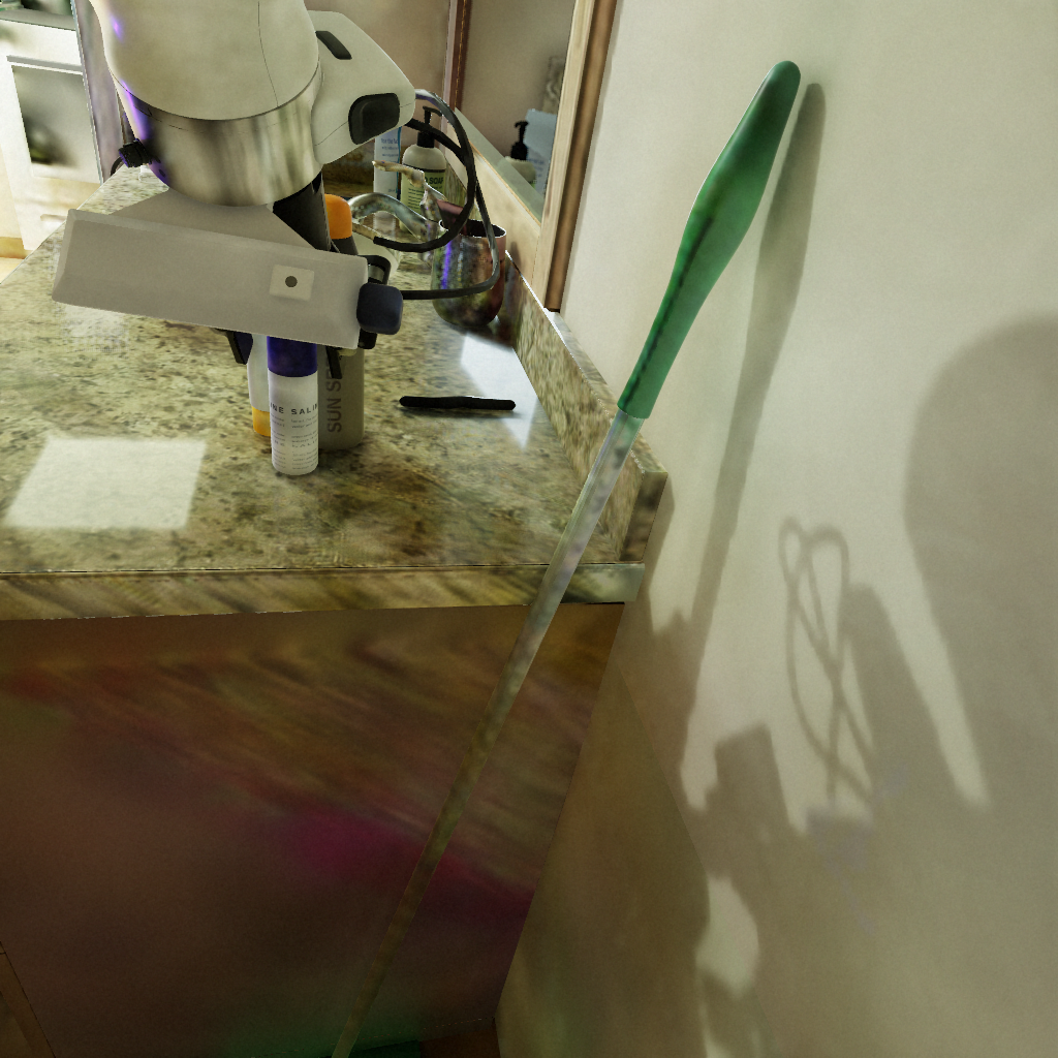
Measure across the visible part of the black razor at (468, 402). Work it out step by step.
True size ≈ 11.2 cm
Endpoints: (399, 400), (515, 404)
Size in the image = √((515 − 399)² + (404 − 400)²) = 116 px
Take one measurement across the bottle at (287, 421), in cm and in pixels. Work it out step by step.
True size ≈ 3.4 cm
Endpoints: (270, 422), (318, 421)
Size in the image = √((318 − 270)² + (422 − 421)²) = 48 px
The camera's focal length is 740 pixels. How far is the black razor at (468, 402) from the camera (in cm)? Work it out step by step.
Depth = focal length × true size / size in the image = 740 × 11.2 / 116 = 71.4 cm
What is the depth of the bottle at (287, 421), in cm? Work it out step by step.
Depth = focal length × true size / size in the image = 740 × 3.4 / 48 = 52.4 cm
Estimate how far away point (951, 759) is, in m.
0.28
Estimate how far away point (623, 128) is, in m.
0.59
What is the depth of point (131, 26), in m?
0.28
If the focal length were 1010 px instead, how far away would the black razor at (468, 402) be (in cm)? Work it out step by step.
Depth = focal length × true size / size in the image = 1010 × 11.2 / 116 = 97.5 cm
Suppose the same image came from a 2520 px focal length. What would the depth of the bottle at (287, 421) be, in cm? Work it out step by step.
Depth = focal length × true size / size in the image = 2520 × 3.4 / 48 = 178.5 cm
